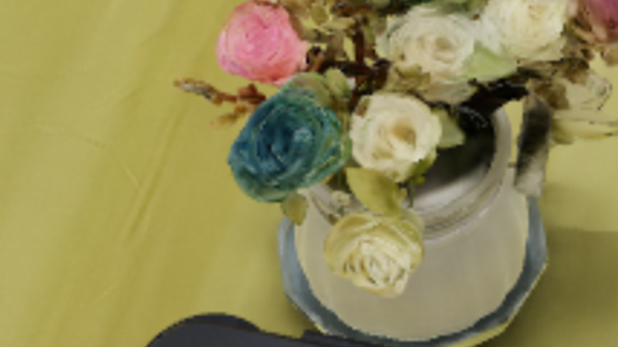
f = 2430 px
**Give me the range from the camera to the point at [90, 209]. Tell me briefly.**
Somewhere near 103.4 cm.

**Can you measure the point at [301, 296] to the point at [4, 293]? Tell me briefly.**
It comes to 12.4 cm.

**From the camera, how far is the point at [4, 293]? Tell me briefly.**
It's roughly 100.8 cm from the lens.

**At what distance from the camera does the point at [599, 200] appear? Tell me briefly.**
The point at [599, 200] sits about 101.1 cm away.

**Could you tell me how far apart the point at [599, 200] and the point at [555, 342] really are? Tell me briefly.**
Around 7.5 cm.

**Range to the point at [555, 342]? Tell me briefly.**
That's 96.6 cm.

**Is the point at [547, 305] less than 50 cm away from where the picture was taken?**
No.

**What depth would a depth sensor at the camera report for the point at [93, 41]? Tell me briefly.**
109.8 cm from the camera.

